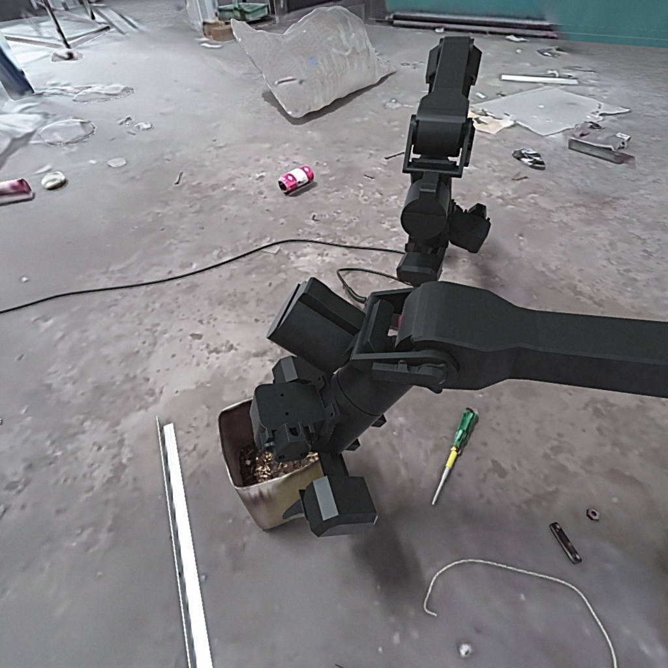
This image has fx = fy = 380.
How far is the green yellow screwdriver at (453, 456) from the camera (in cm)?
60.4
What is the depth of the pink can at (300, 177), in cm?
118.0
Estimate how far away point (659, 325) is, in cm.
24.3
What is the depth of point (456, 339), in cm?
24.3
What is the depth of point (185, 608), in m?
0.459
